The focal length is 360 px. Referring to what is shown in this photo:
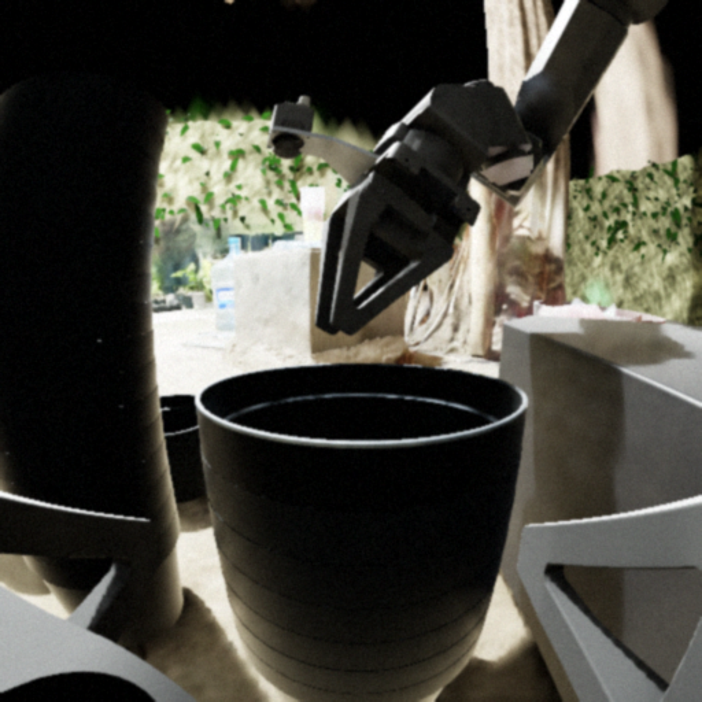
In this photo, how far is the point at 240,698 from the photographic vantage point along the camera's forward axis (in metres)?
0.161

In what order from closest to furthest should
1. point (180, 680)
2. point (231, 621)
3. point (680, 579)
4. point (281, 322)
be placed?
point (680, 579) < point (180, 680) < point (231, 621) < point (281, 322)

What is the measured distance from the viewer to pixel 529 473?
23.9 cm

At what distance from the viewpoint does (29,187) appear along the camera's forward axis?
117mm

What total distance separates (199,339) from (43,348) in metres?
1.408

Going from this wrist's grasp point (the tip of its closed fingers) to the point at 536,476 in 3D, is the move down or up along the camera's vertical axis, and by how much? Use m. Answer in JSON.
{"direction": "down", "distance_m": 0.038}

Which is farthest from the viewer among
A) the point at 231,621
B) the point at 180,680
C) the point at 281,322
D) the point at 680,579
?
the point at 281,322

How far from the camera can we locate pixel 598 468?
16.0 cm

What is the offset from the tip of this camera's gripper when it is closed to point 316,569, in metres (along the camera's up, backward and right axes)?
(-0.012, -0.013, -0.006)

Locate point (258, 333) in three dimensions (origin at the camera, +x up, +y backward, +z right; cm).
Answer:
(4.9, -99.8, -26.3)

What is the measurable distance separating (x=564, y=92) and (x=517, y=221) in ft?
2.885

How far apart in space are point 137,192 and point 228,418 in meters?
0.145

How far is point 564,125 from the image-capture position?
36.1 centimetres

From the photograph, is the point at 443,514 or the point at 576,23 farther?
the point at 576,23

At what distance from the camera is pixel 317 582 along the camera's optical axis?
94mm

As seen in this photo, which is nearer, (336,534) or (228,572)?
(336,534)

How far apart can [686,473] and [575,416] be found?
0.302ft

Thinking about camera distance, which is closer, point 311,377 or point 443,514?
point 443,514

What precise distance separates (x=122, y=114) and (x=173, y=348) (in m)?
1.250

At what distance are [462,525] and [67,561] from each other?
0.736 ft

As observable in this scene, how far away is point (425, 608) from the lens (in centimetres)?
9.7

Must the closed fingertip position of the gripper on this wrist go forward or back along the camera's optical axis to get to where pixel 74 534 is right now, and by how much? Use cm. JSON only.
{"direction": "back", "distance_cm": 3.0}

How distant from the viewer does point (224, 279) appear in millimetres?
1600

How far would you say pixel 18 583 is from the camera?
19.5 centimetres

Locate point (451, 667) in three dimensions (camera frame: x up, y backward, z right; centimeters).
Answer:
(-14.0, -11.1, 4.5)

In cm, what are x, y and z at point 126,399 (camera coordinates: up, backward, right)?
(-2.8, -18.0, -13.0)

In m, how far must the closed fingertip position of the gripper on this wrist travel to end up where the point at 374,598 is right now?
0.029
